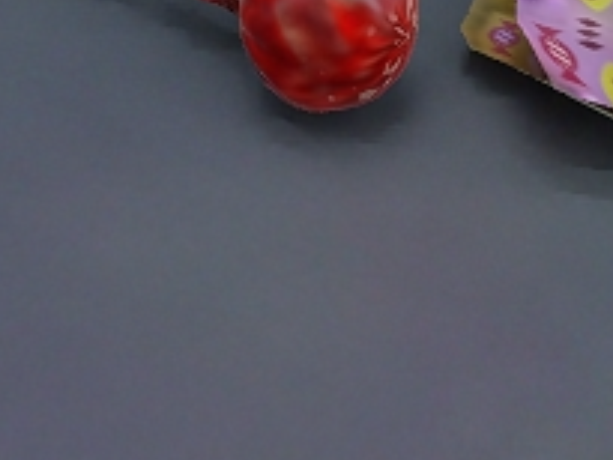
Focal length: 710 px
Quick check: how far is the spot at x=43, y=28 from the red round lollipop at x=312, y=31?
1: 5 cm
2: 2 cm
1
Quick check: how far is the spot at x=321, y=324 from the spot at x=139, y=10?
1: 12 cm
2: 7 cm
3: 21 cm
2
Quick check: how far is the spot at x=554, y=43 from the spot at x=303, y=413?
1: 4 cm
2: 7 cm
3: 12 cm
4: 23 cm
2
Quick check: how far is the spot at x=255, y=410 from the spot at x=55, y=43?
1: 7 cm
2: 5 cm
1
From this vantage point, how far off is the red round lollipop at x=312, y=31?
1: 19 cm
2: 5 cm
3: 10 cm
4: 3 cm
3
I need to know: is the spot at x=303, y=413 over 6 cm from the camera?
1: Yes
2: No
1
